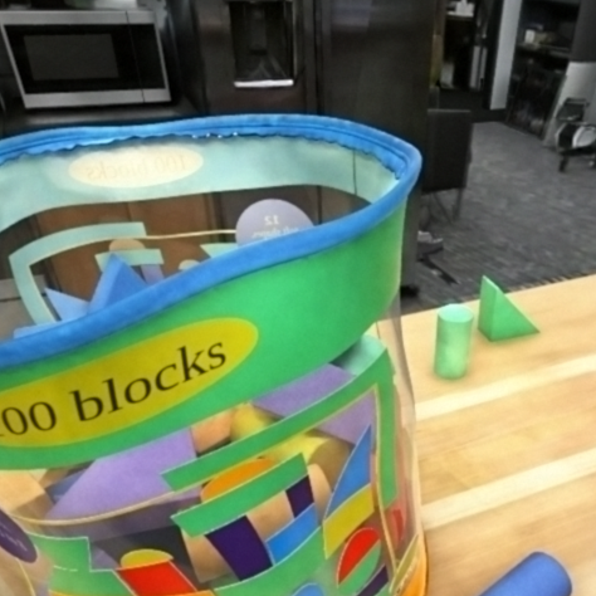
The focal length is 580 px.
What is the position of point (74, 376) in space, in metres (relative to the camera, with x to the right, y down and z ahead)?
(-0.064, 0.025, 0.178)

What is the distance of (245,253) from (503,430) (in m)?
0.43

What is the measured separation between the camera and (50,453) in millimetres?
188

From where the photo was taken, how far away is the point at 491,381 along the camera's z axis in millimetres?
617

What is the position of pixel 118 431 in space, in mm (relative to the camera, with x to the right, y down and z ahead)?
(-56, 45, 189)

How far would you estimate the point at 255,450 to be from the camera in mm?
213

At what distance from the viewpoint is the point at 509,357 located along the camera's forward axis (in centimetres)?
65.7

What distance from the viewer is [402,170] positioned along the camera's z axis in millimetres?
295

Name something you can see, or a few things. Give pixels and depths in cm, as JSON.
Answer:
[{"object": "clear round tub", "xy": [279, 445], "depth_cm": 21.8}]

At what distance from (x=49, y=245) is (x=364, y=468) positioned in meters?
0.29

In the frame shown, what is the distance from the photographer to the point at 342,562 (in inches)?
10.41

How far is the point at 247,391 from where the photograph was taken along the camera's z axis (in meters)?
0.20

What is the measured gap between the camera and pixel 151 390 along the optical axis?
0.623 feet
